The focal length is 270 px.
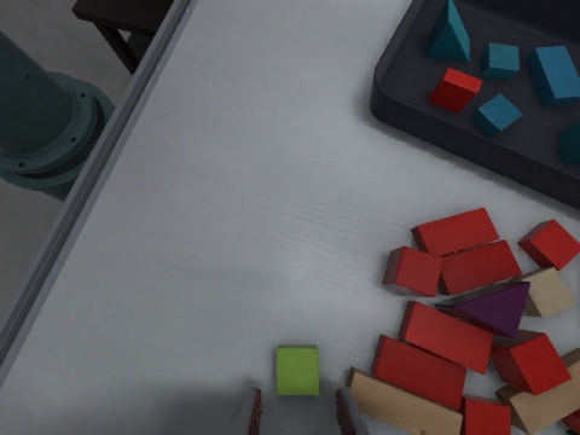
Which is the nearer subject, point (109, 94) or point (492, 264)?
point (492, 264)

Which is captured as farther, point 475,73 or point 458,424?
point 475,73

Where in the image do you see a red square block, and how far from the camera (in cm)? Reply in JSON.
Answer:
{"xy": [541, 242], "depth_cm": 21.1}

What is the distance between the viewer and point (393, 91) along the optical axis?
10.38 inches

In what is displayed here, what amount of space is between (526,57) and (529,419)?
0.317 metres

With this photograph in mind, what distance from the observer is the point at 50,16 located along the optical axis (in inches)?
50.08

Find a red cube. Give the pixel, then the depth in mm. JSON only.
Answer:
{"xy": [407, 268], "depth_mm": 192}

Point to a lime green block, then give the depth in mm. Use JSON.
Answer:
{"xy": [290, 359], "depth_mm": 190}

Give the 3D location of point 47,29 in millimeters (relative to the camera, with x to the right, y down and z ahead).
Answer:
(-1120, -870, 1251)

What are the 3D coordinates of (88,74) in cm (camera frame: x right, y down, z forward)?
(-87.9, -62.6, 118.1)

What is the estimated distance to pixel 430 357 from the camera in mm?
192

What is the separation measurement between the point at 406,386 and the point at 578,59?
35.7 centimetres

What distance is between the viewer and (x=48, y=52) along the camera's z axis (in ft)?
3.986

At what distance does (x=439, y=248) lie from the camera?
210 millimetres

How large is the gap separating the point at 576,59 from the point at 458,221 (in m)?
0.231

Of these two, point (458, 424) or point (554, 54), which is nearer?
point (458, 424)

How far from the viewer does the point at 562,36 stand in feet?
0.903

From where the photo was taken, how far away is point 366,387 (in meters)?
0.184

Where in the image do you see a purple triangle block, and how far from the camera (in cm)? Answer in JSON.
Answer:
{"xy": [489, 302], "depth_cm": 18.5}

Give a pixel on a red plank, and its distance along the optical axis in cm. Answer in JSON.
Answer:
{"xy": [427, 323], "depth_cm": 19.6}

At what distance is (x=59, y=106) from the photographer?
297 millimetres

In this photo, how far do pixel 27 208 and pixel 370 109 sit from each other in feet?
4.306
